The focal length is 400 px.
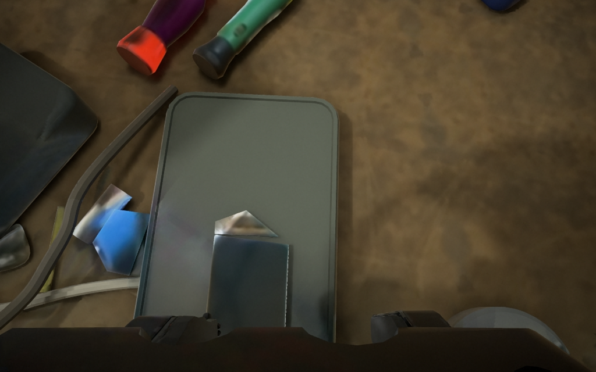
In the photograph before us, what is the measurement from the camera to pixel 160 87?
8.03 inches

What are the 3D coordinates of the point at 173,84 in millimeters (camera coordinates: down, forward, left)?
(-52, 205, 63)

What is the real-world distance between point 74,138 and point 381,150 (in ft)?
0.470

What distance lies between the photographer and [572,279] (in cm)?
17.8

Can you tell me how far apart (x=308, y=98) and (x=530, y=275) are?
0.127 meters

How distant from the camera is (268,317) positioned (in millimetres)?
155

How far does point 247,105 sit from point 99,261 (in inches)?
3.78

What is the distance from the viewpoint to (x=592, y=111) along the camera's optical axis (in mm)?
203

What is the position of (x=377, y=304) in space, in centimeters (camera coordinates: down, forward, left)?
(5.1, 17.4, -3.4)

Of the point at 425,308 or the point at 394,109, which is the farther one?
the point at 394,109

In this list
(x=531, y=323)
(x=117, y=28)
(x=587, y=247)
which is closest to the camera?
(x=531, y=323)

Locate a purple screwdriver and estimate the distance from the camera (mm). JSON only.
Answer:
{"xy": [155, 31], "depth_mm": 194}

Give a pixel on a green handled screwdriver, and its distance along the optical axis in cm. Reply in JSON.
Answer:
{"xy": [239, 31], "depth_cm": 19.7}

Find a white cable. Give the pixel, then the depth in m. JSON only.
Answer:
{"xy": [58, 296], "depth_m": 0.166}

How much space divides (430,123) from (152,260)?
5.69 inches

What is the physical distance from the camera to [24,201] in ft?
0.583

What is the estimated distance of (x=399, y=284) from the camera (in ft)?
0.579

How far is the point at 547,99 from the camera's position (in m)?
0.204

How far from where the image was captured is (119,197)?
177mm

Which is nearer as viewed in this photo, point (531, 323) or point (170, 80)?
point (531, 323)
